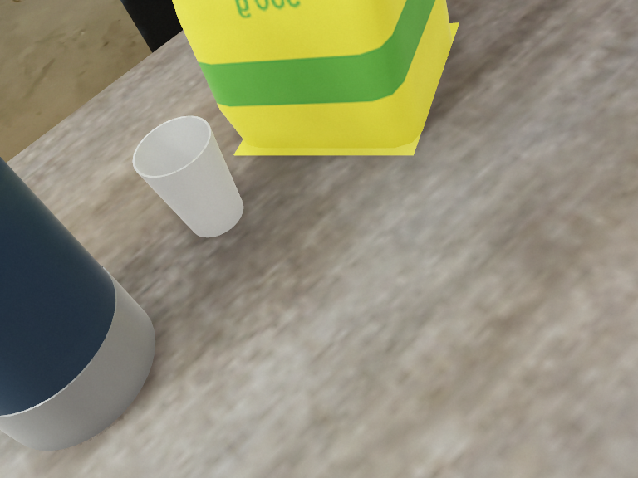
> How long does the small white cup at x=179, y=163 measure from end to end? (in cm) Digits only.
5.7
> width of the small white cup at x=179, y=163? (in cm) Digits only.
3.4
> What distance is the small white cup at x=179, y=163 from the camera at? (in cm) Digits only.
33.5
